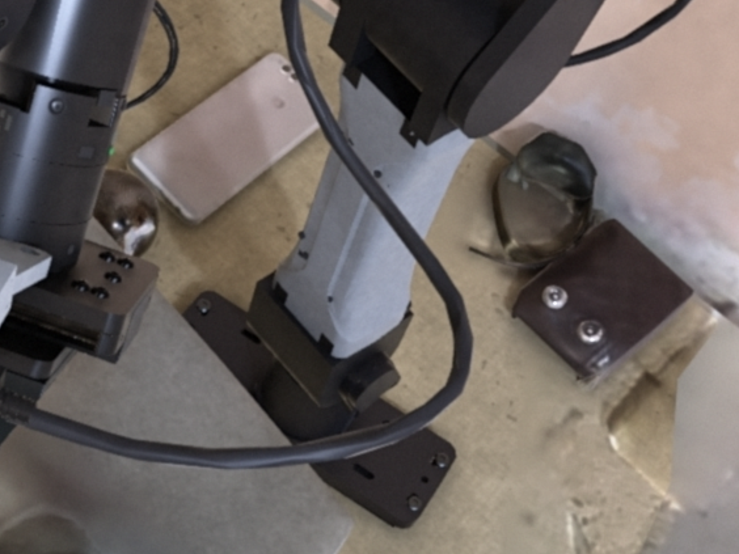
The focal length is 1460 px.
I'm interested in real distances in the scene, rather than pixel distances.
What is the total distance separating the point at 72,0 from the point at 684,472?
718 mm

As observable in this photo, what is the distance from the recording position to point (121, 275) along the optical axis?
0.437 metres

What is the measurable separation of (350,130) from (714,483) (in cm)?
46.6

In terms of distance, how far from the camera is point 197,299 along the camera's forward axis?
0.959 meters

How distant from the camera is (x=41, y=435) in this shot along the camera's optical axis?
61.3 cm

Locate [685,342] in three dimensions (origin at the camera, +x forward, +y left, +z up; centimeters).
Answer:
(107.6, -22.7, -4.8)

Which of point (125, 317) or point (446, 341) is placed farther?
point (446, 341)

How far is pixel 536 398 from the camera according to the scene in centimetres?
101.0

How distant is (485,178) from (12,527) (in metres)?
0.605

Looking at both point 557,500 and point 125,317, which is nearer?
point 125,317

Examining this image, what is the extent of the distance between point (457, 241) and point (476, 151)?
92mm

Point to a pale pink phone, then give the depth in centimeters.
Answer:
(173, 168), 102.7 centimeters

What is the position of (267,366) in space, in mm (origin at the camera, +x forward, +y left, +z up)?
(944, 66, -58)

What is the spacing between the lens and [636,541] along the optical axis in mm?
967

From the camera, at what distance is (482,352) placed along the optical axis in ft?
3.347

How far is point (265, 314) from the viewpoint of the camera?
0.821 meters

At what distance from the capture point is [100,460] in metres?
0.614
